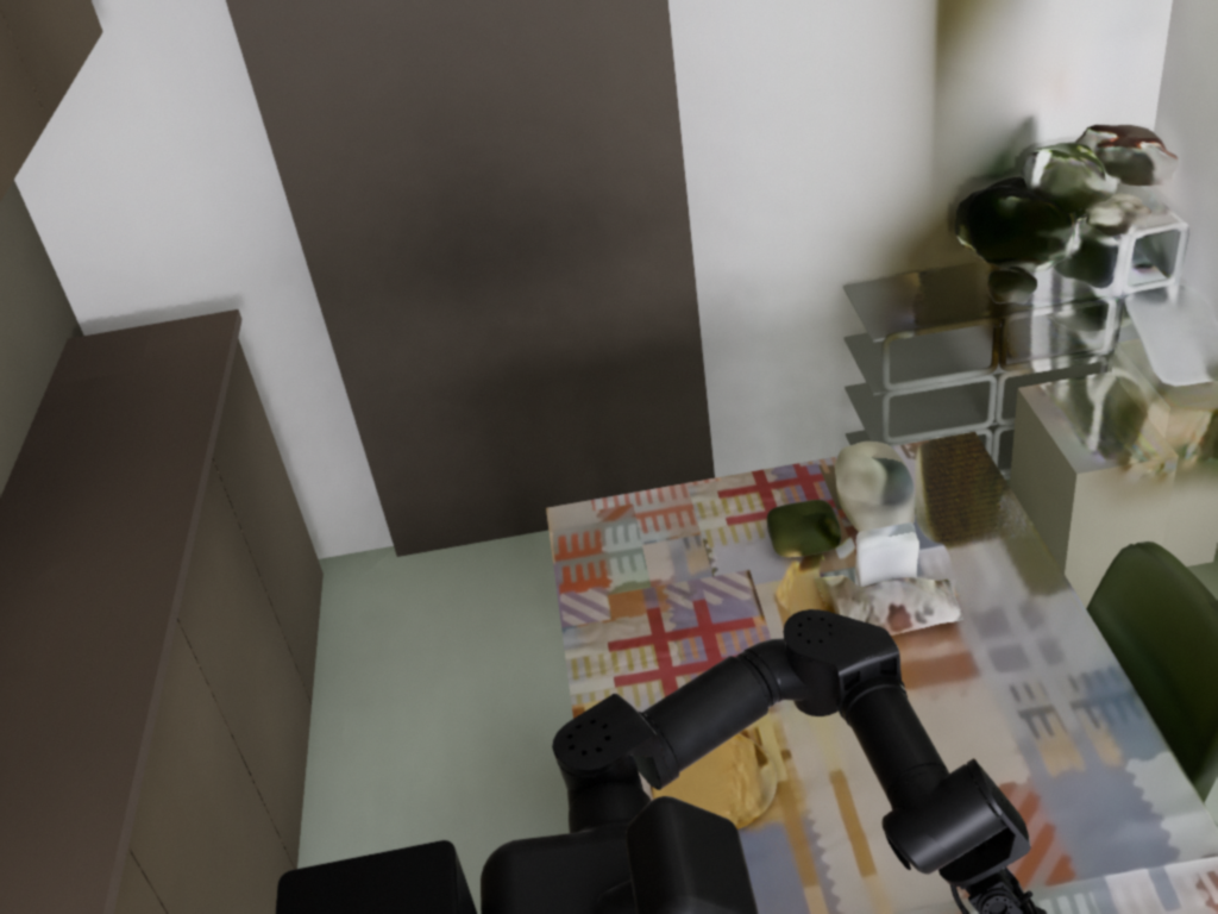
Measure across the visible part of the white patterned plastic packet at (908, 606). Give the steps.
Physical size ≈ 23.6 cm
Opposite edges: (824, 603), (958, 608)
Size in the image = sqrt((958 - 824)^2 + (608 - 603)^2) = 134 px
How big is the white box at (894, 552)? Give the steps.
Physical size ≈ 11.2 cm
Opposite edges: (856, 559), (919, 548)
Size in the image = sqrt((919 - 856)^2 + (559 - 548)^2) = 64 px
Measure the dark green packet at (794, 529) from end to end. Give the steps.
Physical size ≈ 13.2 cm
Opposite edges: (769, 534), (838, 522)
Size in the image = sqrt((838 - 769)^2 + (534 - 522)^2) = 70 px
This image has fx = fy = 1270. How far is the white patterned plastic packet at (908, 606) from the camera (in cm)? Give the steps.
Distance = focal length * physical size / size in the image = 1270 * 23.6 / 134 = 223.7 cm
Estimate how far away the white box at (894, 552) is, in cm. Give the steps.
Distance = focal length * physical size / size in the image = 1270 * 11.2 / 64 = 222.2 cm
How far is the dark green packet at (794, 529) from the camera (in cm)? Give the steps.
Distance = focal length * physical size / size in the image = 1270 * 13.2 / 70 = 239.5 cm
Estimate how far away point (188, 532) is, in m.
2.414
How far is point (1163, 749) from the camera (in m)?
1.986
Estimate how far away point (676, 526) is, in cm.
255.3
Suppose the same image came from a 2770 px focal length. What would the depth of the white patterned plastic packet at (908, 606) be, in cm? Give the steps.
Distance = focal length * physical size / size in the image = 2770 * 23.6 / 134 = 487.9 cm
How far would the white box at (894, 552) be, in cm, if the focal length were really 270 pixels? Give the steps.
Distance = focal length * physical size / size in the image = 270 * 11.2 / 64 = 47.2 cm
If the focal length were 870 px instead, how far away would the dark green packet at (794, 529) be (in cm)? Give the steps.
Distance = focal length * physical size / size in the image = 870 * 13.2 / 70 = 164.1 cm
